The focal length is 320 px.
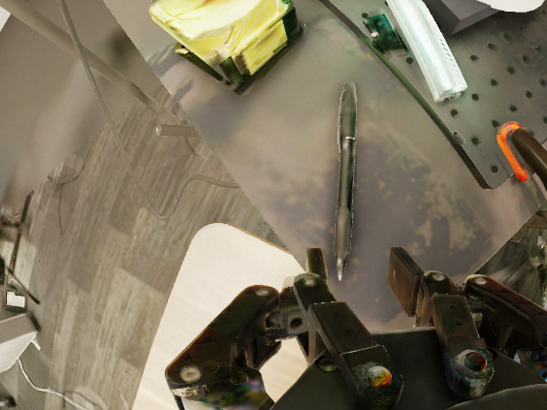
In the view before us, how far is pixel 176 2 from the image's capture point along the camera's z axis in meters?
0.174

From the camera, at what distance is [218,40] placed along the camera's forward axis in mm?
176

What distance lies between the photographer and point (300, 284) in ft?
0.388

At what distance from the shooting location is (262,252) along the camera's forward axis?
14.84 inches

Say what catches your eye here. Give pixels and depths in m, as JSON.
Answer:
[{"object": "pen", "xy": [346, 170], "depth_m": 0.212}]

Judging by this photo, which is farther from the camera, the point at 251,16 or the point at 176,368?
the point at 251,16

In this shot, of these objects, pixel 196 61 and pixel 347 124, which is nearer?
pixel 347 124

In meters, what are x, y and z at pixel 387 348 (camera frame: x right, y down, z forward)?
(0.033, 0.042, 0.083)

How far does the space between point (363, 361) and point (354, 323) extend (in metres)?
0.018

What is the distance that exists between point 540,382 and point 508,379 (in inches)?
0.43

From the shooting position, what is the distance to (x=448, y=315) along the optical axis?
84mm

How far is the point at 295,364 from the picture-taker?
1.184 ft

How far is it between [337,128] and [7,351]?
1.747 m

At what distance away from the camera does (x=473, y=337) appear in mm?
70

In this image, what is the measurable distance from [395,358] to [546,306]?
4.201ft

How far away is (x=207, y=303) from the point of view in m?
0.382

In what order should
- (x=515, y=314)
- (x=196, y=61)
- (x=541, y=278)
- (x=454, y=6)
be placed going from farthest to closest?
(x=541, y=278)
(x=196, y=61)
(x=454, y=6)
(x=515, y=314)

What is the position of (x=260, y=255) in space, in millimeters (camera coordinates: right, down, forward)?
(-16, 60, 377)
